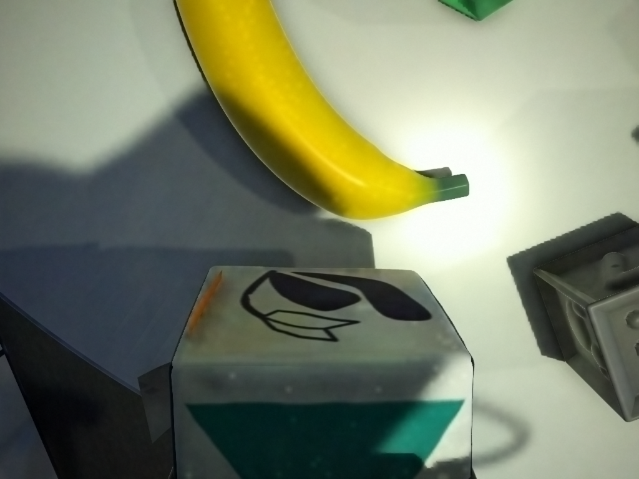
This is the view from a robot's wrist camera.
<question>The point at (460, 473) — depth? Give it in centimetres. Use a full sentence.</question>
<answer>From where the picture was taken, the point at (460, 473) is about 13.3 centimeters away.</answer>
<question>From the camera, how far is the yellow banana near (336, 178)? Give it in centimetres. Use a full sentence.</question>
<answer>The distance between the camera and the yellow banana near (336, 178) comes out to 20.5 centimeters.</answer>
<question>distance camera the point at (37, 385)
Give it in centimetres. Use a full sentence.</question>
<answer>The camera is separated from the point at (37, 385) by 107.3 centimeters.</answer>
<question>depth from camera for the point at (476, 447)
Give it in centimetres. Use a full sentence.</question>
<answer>The image puts the point at (476, 447) at a depth of 27.0 centimeters.</answer>
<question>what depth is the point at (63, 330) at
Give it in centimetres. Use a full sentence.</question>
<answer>The point at (63, 330) has a depth from the camera of 25.7 centimeters.</answer>
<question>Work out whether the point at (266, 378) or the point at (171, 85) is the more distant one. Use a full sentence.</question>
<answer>For the point at (266, 378) versus the point at (171, 85), the deeper object is the point at (171, 85).</answer>
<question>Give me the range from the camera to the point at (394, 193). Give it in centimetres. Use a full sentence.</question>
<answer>The distance between the camera and the point at (394, 193) comes out to 21.1 centimeters.</answer>
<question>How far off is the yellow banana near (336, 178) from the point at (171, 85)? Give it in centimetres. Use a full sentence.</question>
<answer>The segment joining the point at (171, 85) and the yellow banana near (336, 178) has a length of 9.0 centimeters.</answer>
